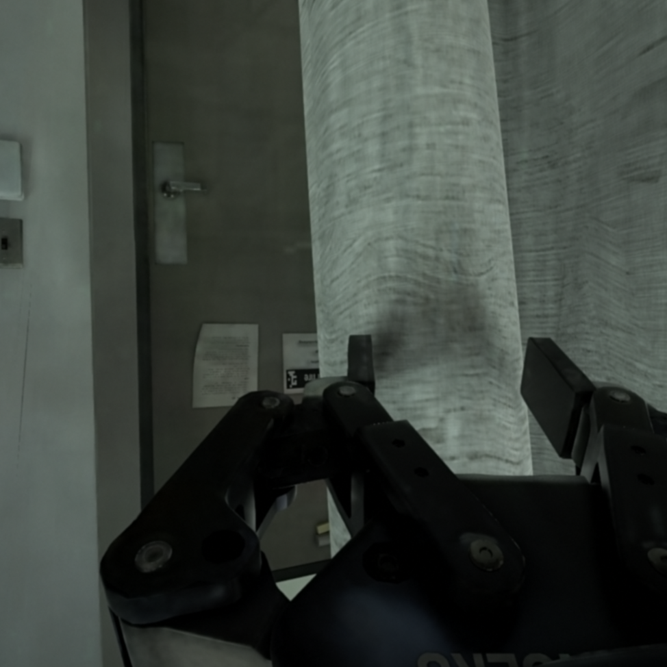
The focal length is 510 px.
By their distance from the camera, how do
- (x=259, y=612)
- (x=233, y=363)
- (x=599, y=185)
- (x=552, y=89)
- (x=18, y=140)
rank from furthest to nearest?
(x=233, y=363) > (x=18, y=140) > (x=552, y=89) > (x=599, y=185) > (x=259, y=612)

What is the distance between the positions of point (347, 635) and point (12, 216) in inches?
51.79

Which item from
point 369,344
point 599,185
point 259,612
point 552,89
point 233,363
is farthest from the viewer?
point 233,363

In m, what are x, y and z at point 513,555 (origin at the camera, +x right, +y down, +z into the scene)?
(0.026, 0.032, 0.072)

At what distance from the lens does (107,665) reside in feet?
5.017

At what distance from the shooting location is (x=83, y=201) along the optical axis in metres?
1.192

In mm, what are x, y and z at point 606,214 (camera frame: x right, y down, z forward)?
(133, -58, 246)

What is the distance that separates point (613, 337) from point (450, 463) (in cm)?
12.8

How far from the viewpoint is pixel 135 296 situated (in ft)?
5.197

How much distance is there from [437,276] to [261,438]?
91 mm

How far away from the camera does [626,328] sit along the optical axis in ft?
0.773

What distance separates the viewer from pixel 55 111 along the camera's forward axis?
1.167 m

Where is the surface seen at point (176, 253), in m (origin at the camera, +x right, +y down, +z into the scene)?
(-0.509, -0.261, 1.634)

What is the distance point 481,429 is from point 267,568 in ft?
0.348

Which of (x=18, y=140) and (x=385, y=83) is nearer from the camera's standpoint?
(x=385, y=83)

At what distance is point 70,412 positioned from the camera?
3.877 ft

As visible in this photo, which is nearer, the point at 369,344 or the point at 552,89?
the point at 369,344

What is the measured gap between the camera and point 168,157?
1.625m

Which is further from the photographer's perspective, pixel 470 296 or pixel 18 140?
pixel 18 140

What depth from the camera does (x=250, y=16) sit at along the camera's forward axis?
5.666 feet

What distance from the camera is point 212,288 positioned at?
1.677 metres

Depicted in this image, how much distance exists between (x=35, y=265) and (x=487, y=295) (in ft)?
4.025

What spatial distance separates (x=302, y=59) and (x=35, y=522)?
1.270m
